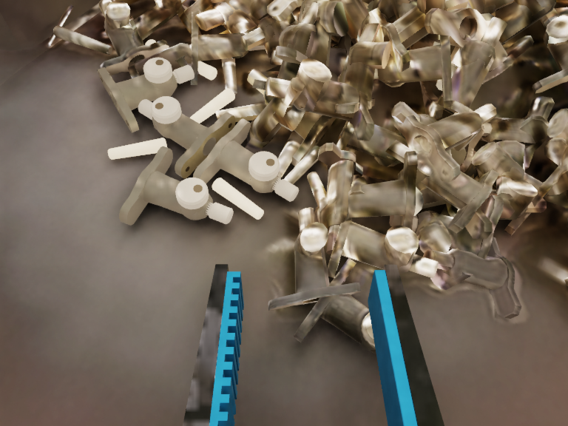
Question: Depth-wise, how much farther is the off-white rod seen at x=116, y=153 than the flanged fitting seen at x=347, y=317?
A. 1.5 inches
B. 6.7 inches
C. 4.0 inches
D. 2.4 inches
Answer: A

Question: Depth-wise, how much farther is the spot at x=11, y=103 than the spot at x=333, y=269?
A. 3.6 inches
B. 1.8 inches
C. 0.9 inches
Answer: B

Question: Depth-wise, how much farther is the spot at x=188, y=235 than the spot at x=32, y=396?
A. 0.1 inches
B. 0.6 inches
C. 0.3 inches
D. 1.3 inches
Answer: D

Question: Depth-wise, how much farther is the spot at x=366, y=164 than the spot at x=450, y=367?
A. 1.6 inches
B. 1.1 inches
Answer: A

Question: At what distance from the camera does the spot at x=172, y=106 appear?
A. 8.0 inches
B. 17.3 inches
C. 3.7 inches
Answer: A

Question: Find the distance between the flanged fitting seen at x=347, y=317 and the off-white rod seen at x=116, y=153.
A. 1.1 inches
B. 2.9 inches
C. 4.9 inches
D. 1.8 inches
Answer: C

